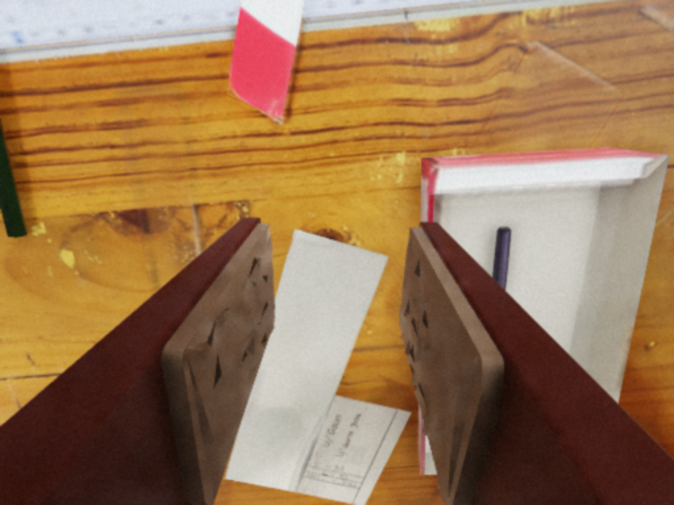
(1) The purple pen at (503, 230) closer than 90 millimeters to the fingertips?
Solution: No.
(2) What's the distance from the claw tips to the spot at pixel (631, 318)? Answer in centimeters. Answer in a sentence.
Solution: From the end effector fingertips to the spot at pixel (631, 318) it is 19.0 centimeters.
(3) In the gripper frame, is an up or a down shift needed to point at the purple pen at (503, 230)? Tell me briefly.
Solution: Move the gripper down.
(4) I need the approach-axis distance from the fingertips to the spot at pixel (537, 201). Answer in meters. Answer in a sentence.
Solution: Looking down the gripper's axis, the fingertips are behind the spot at pixel (537, 201) by 0.106 meters.
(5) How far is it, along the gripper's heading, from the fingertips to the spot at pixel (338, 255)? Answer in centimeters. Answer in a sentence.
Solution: Along where the gripper points, the separation between its tips and the spot at pixel (338, 255) is 10.1 centimeters.
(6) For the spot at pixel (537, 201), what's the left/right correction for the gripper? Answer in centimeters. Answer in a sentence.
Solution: The arm's lateral step to align the jaws with the spot at pixel (537, 201) is 9.6 centimeters to the right.
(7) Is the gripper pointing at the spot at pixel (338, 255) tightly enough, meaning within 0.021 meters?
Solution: No.
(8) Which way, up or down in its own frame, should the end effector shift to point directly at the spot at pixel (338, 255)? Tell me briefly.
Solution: You'd move down.
